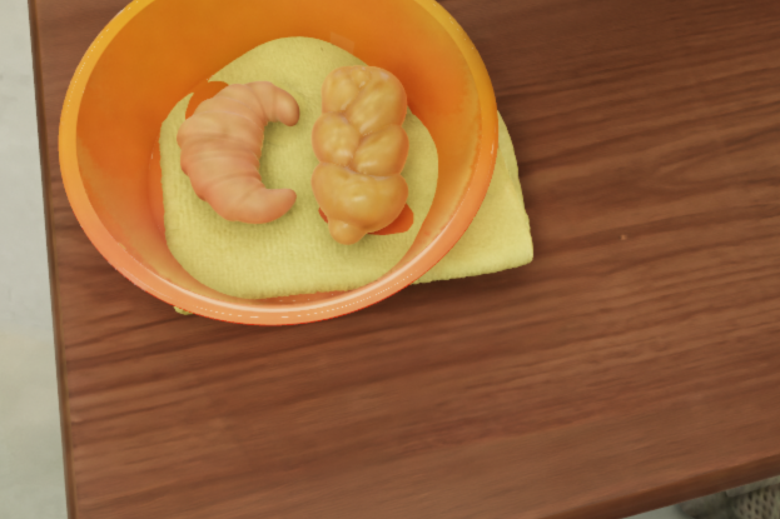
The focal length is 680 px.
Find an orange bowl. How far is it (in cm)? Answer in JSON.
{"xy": [192, 34], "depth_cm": 29.2}
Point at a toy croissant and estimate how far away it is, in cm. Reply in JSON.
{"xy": [238, 116], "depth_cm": 27.4}
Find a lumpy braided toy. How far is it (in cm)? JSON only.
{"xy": [351, 115], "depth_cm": 27.4}
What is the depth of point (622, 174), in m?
0.313
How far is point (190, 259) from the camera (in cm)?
27.2
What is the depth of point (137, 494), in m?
0.255
